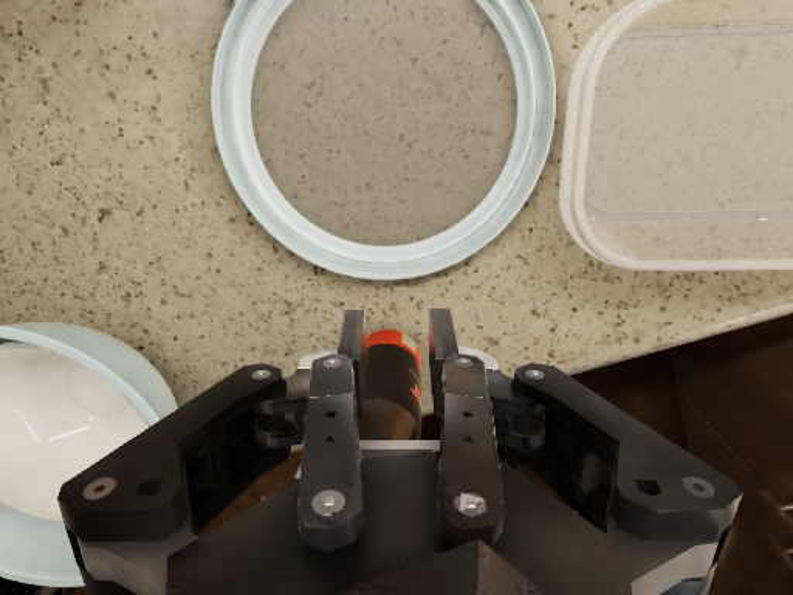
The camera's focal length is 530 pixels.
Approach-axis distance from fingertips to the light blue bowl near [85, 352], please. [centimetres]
Roughly 8 centimetres

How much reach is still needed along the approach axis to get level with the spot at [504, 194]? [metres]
Roughly 0.13 metres

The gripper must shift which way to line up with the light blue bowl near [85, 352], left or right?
Left

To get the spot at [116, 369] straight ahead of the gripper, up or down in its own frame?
Down

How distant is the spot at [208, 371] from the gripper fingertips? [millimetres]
Roughly 224 millimetres

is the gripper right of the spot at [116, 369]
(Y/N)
Y

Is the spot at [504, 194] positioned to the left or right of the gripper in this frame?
Right

